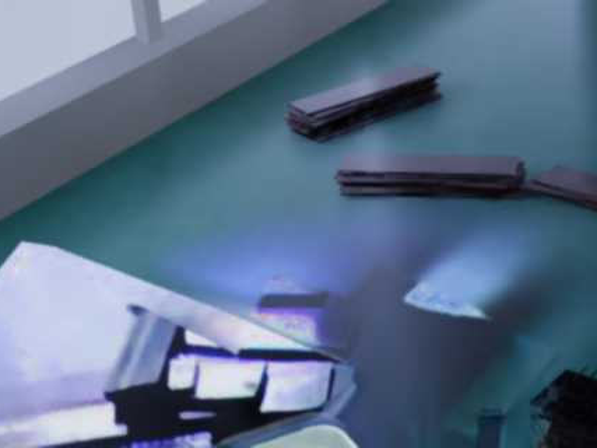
1. Give me the depth of pixel (417,185).
A. 594 cm
B. 352 cm
C. 123 cm
D. 208 cm
D
2. What's the difference between how far pixel (340,108) is and how far pixel (326,445) is from the camera?
A. 78 cm
B. 116 cm
C. 255 cm
D. 172 cm
A
3. How far does pixel (531,186) lie from the point of view of this shot?
A. 204 cm
B. 353 cm
A
4. Work out whether pixel (354,160) or pixel (341,431) is the more distant one.
A. pixel (354,160)
B. pixel (341,431)
A
5. Give me the range from the camera to pixel (357,163).
A. 44 cm
B. 97 cm
C. 467 cm
D. 212 cm
D
6. Pixel (417,185) from pixel (357,163), distance?
A. 5 cm
B. 10 cm
B
